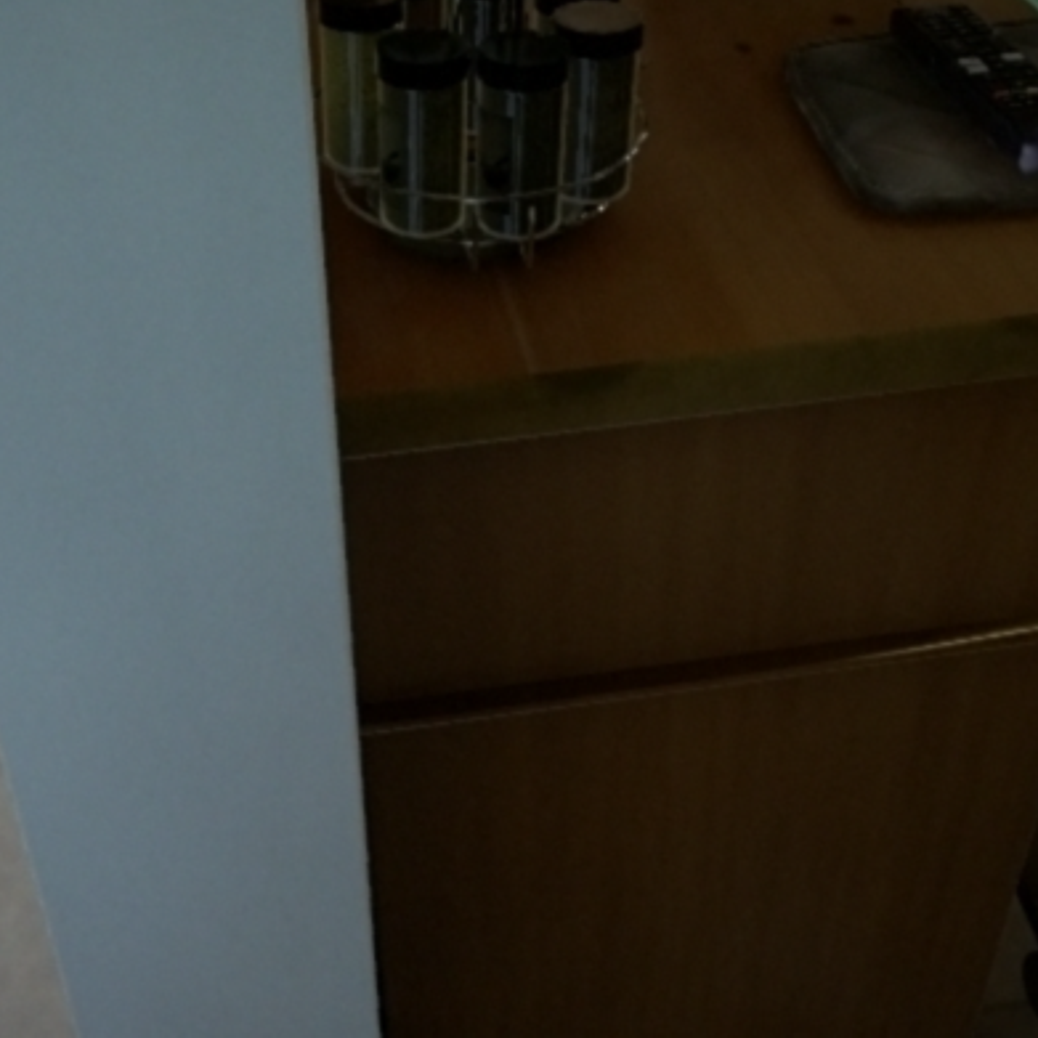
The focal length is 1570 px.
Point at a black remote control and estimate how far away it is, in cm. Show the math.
Pixel: (978, 75)
Edge pixels: (964, 116), (1024, 55)
Apparent size = sqrt((1024 - 964)^2 + (116 - 55)^2) = 86 px
True size ≈ 5.0 cm
Depth = focal length * true size / apparent size = 1570 * 5.0 / 86 = 91.3 cm
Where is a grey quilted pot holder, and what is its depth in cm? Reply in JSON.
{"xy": [917, 168], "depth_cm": 81.8}
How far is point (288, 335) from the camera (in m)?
0.523
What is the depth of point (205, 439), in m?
0.544
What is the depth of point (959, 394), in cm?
82.5
